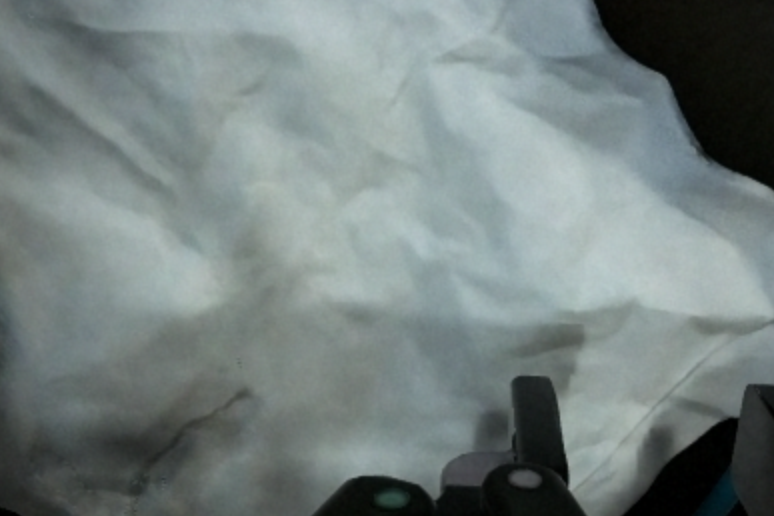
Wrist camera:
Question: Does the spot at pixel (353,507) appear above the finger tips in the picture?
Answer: no

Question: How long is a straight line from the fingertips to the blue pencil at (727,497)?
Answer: 7.9 centimetres

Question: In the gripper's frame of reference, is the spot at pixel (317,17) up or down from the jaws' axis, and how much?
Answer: 7.4 centimetres up

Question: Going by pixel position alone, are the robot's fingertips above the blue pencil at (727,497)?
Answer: yes

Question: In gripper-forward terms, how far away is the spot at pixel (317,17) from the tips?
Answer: 4.4 centimetres

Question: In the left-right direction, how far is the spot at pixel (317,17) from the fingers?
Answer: 6.5 centimetres left

